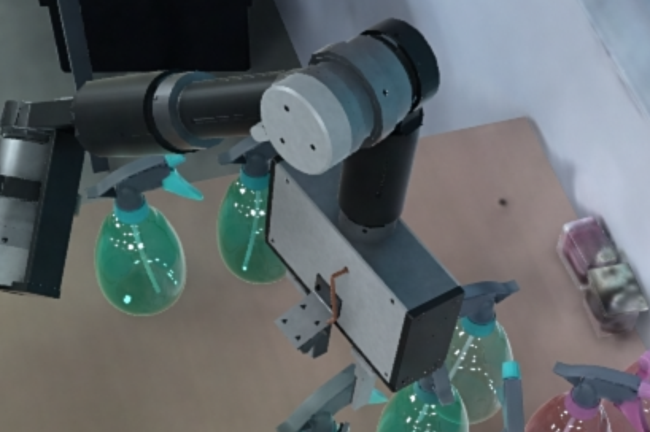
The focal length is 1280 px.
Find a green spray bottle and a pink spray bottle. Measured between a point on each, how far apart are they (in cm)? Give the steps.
Green spray bottle: at (134, 285), depth ≈ 121.1 cm
Pink spray bottle: at (553, 431), depth ≈ 114.2 cm
Offset across the image ≈ 41.8 cm
Depth offset = 121.1 − 114.2 = 6.9 cm
Straight-line distance = √(offset across the image² + depth offset²) = √(41.8² + 6.9²) = 42.4 cm
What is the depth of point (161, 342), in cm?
125.9
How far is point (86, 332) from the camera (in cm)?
125.3
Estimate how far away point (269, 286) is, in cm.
131.2
